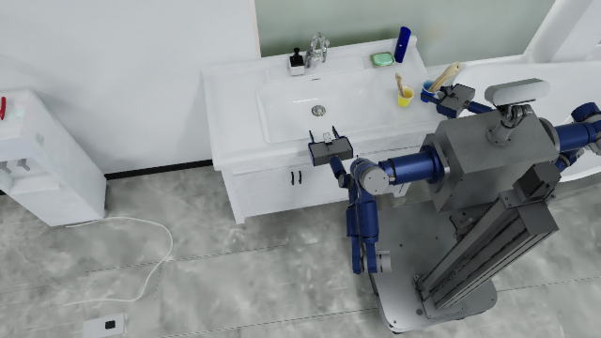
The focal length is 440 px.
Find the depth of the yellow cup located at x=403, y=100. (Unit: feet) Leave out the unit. 6.1
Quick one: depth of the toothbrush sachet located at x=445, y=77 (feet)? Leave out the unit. 5.9
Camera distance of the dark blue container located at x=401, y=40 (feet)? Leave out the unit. 6.4
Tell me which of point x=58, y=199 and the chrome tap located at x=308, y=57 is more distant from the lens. point x=58, y=199
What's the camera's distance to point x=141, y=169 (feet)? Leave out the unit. 8.6
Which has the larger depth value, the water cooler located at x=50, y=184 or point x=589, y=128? water cooler located at x=50, y=184
